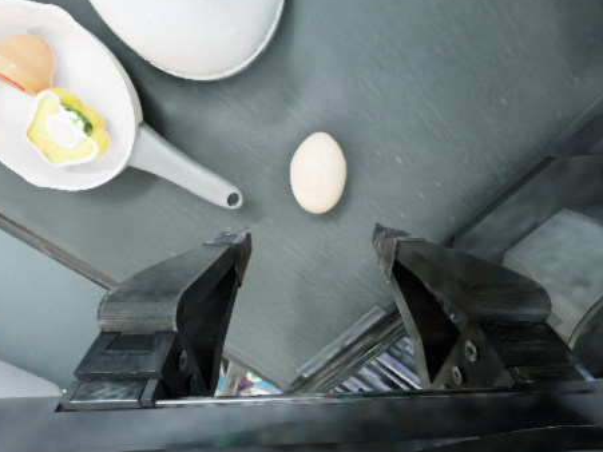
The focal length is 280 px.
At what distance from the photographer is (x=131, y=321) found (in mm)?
70

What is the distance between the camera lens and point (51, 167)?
23.0 cm

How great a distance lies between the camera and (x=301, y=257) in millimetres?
278

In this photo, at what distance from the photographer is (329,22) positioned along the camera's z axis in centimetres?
20.6

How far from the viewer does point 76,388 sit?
0.196 feet

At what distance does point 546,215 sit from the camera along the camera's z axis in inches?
8.51

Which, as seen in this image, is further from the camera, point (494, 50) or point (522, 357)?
point (494, 50)

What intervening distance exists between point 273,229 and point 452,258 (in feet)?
0.618

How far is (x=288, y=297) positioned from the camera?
11.66 inches

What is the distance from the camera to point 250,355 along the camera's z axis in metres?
0.327

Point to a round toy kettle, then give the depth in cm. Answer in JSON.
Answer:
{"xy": [210, 19], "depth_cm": 15.7}

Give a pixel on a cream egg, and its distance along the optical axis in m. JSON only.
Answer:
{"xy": [312, 159], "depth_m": 0.200}

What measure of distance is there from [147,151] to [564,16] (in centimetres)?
31.9

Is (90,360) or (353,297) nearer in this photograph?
(90,360)

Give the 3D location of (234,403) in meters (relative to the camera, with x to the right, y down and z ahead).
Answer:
(-0.015, 0.039, 0.060)

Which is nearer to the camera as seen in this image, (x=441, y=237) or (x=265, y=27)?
(x=265, y=27)

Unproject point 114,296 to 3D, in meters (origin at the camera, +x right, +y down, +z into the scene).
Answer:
(-0.048, 0.018, 0.071)

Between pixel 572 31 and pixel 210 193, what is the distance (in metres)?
0.293

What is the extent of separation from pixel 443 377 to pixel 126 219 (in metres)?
0.277
